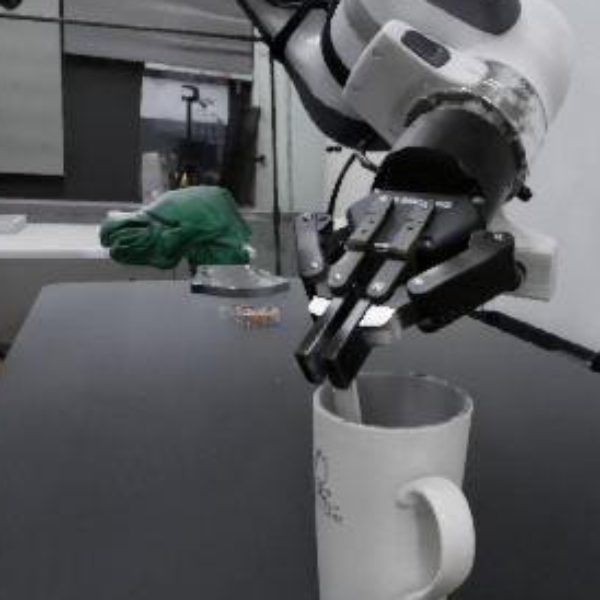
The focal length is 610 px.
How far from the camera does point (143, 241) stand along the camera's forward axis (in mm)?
1966

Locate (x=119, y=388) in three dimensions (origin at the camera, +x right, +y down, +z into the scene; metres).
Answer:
(-0.184, 0.092, 0.722)

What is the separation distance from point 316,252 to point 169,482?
274mm

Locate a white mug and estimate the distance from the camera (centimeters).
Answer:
(375, 598), 31.1 centimeters

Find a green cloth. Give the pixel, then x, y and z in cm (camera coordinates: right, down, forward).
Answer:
(222, 233), at (-22.7, -22.5, 205.8)

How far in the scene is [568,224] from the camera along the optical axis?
1402 millimetres

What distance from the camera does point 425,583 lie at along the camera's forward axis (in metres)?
0.31

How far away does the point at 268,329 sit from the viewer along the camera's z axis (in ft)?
3.19

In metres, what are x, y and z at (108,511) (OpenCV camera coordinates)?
(-0.126, 0.145, 0.475)

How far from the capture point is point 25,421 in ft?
2.09

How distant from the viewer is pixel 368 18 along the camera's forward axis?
40.1 cm

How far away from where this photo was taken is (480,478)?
0.50 meters

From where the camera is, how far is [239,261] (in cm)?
204.4

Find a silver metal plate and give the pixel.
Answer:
(206, 281)
